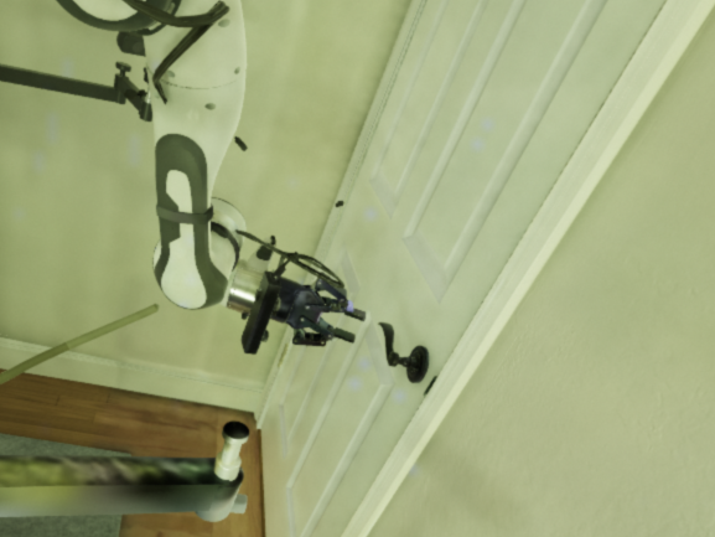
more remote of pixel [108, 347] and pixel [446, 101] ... pixel [108, 347]
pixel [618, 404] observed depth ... 501 millimetres
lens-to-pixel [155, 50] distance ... 573 millimetres
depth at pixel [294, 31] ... 1403 millimetres
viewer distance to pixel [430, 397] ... 797 millimetres
